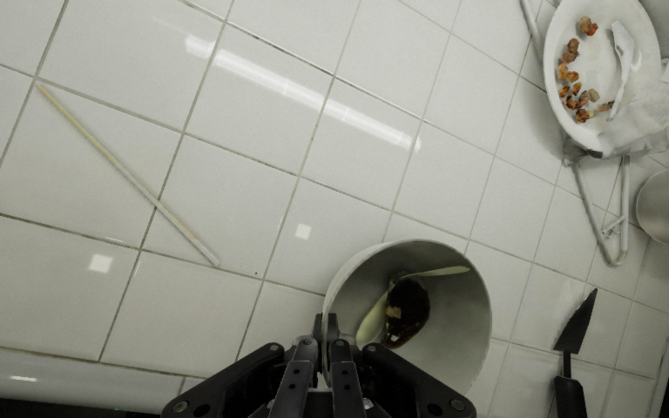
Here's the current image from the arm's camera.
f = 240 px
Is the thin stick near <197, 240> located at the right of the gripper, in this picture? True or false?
false

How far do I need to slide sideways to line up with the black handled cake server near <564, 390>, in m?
right 0.313 m

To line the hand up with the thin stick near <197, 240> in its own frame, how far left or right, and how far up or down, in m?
left 0.120 m, then up 0.061 m

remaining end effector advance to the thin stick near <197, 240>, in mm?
37 mm

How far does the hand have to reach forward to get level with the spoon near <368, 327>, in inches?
1.9 in

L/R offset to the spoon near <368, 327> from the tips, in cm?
right 3.9 cm

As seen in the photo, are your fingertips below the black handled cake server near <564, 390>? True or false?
false

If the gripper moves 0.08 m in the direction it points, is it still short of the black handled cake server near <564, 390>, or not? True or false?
true

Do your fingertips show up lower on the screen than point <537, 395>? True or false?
false

